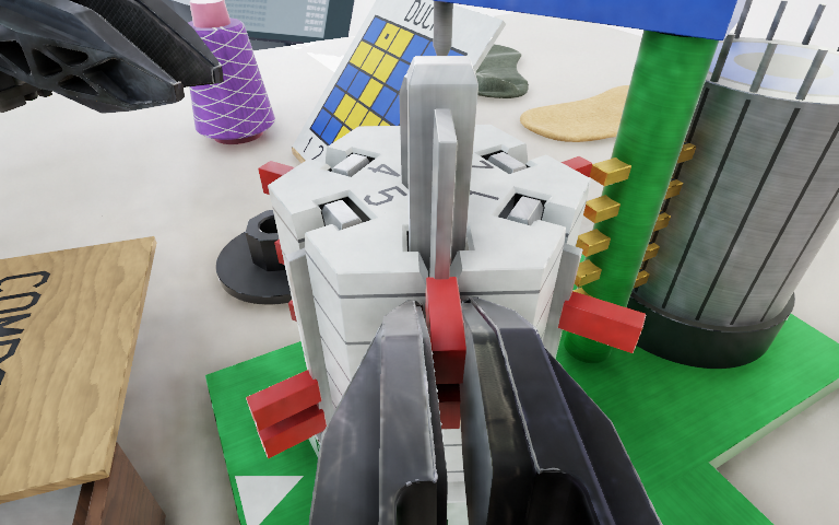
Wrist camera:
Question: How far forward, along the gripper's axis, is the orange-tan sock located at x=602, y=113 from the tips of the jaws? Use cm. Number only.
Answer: 37.1

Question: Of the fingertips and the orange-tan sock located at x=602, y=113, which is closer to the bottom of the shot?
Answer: the fingertips

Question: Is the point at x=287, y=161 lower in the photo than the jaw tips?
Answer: no

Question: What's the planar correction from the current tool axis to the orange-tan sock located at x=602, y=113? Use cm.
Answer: 17.8 to the right; 3.7 down

